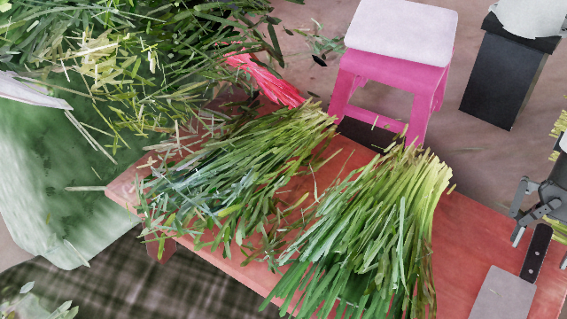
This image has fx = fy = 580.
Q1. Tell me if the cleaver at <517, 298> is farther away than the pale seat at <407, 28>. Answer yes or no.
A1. no

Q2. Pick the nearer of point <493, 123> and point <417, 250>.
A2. point <417, 250>

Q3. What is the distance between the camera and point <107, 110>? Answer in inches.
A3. 34.9

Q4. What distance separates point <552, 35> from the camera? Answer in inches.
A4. 51.9

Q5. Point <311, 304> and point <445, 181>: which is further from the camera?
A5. point <445, 181>

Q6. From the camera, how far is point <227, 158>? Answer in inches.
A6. 37.6

